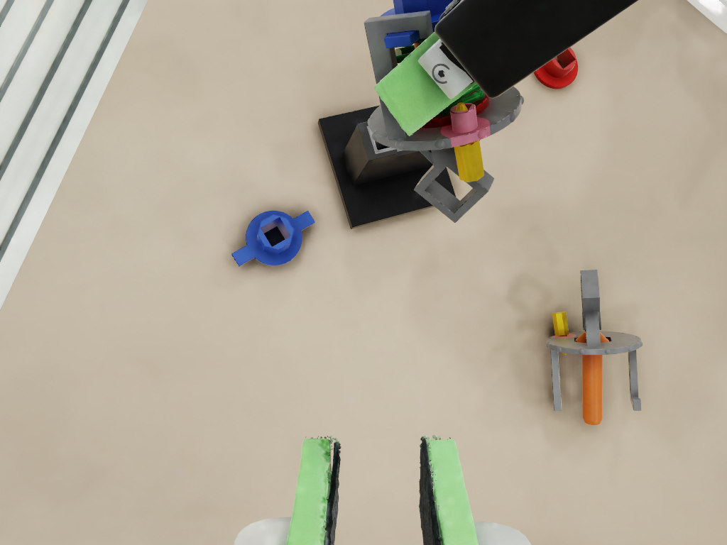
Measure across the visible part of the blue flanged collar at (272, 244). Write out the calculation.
True span ≈ 3.9 cm
Edge pixels: (272, 210), (273, 266)
Apparent span = √((273 − 272)² + (266 − 210)²) = 56 px
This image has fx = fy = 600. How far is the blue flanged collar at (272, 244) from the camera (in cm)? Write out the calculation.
Depth = focal length × true span / apparent span = 600 × 3.9 / 56 = 41.8 cm
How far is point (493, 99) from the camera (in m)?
0.24
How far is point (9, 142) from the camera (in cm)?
52.4
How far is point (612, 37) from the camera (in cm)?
50.8
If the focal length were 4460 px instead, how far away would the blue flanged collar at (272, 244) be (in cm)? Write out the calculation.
Depth = focal length × true span / apparent span = 4460 × 3.9 / 56 = 310.6 cm
